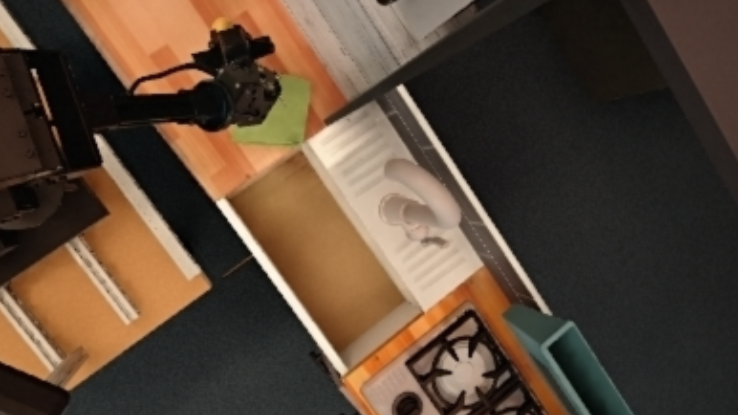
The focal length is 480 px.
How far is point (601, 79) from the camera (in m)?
1.367
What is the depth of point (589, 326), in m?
1.455
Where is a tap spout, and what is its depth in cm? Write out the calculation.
Position in the image: (442, 205)
Opposite edges: (386, 164), (451, 229)
Size in pixels = sqrt((451 - 386)^2 + (229 - 164)^2) = 92 px
True size ≈ 10.5 cm
Depth = focal length * true size / size in pixels = 480 * 10.5 / 92 = 54.8 cm
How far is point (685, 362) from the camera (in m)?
1.525
